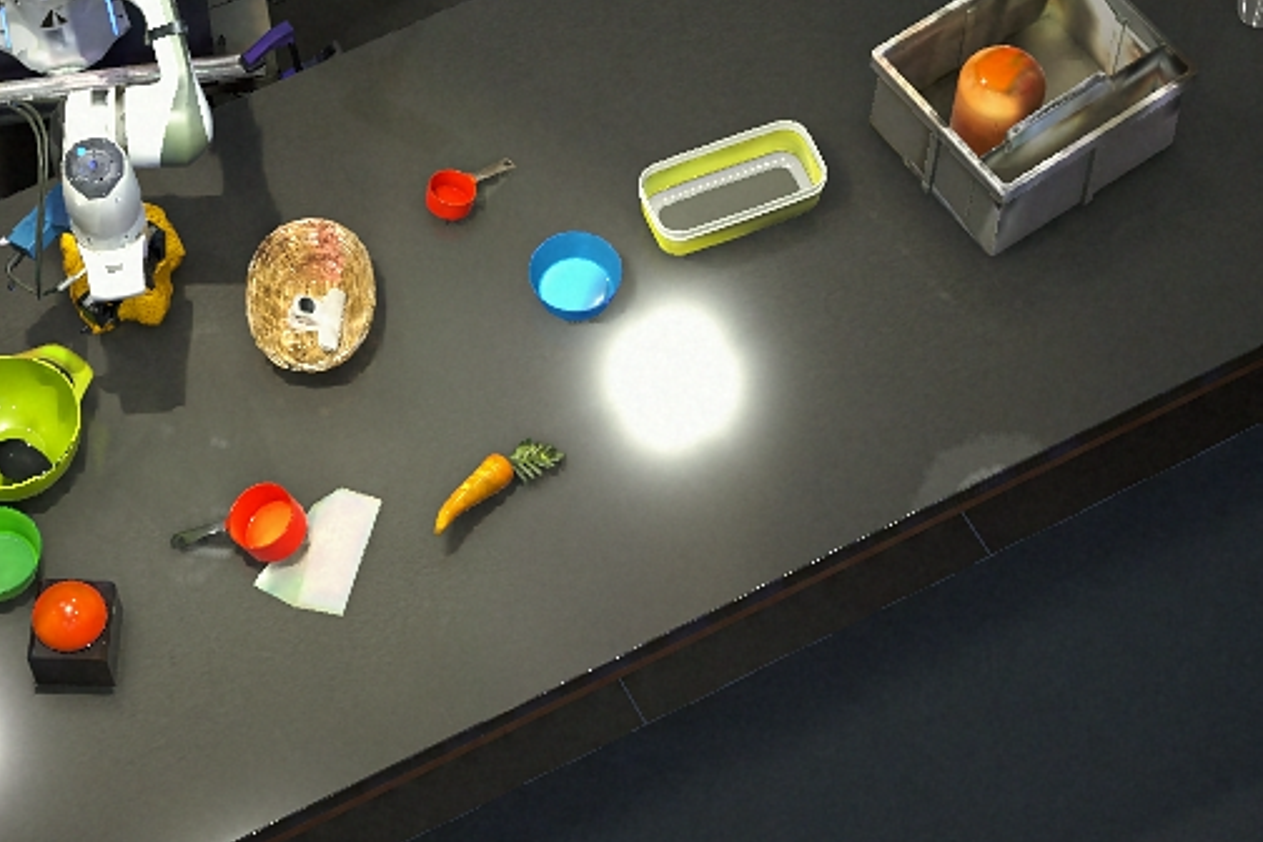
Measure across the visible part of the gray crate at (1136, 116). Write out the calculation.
Real size ≈ 35.3 cm
Edges: (914, 173), (1141, 12)
Size in the image = sqrt((1141 - 914)^2 + (173 - 12)^2) = 278 px
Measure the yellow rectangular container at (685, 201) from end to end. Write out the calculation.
Real size ≈ 24.6 cm
Edges: (647, 217), (821, 156)
Size in the image = sqrt((821 - 647)^2 + (217 - 156)^2) = 184 px
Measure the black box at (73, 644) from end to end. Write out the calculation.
Real size ≈ 13.7 cm
Edges: (70, 686), (79, 578)
Size in the image = sqrt((79 - 70)^2 + (686 - 578)^2) = 108 px
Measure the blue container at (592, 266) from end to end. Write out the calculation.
Real size ≈ 11.3 cm
Edges: (543, 305), (606, 243)
Size in the image = sqrt((606 - 543)^2 + (305 - 243)^2) = 88 px
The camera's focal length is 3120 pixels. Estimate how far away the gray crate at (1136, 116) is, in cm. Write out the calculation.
Distance from the camera = focal length * real size / size in the image = 3120 * 35.3 / 278 = 396.2 cm
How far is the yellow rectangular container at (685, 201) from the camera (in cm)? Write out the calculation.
Distance from the camera = focal length * real size / size in the image = 3120 * 24.6 / 184 = 417.1 cm
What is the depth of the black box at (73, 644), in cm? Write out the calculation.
Distance from the camera = focal length * real size / size in the image = 3120 * 13.7 / 108 = 395.8 cm
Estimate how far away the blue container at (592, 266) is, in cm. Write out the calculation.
Distance from the camera = focal length * real size / size in the image = 3120 * 11.3 / 88 = 400.6 cm
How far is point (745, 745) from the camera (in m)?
4.66
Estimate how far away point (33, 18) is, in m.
4.20
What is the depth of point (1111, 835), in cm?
456.3
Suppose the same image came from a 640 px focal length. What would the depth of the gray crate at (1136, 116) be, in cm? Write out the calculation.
Distance from the camera = focal length * real size / size in the image = 640 * 35.3 / 278 = 81.3 cm
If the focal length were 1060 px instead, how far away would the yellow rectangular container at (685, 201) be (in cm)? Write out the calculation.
Distance from the camera = focal length * real size / size in the image = 1060 * 24.6 / 184 = 141.7 cm
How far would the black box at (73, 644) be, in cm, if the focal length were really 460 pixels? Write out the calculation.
Distance from the camera = focal length * real size / size in the image = 460 * 13.7 / 108 = 58.4 cm
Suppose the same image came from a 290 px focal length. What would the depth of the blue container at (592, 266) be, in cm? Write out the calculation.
Distance from the camera = focal length * real size / size in the image = 290 * 11.3 / 88 = 37.2 cm
